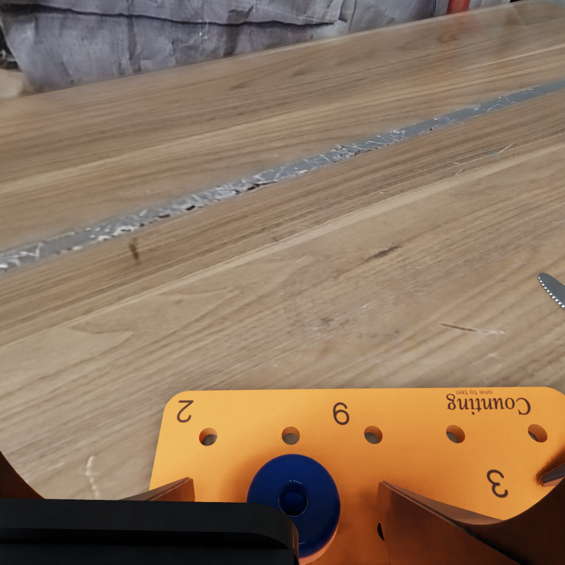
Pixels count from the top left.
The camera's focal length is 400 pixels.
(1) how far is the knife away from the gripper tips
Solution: About 22cm.
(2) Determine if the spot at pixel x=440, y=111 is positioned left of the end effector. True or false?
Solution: False.
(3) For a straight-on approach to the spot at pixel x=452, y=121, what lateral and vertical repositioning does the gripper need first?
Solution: Right: 17cm; up: 12cm.
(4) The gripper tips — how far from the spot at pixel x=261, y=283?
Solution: About 14cm.
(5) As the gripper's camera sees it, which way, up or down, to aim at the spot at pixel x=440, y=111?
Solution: Up.
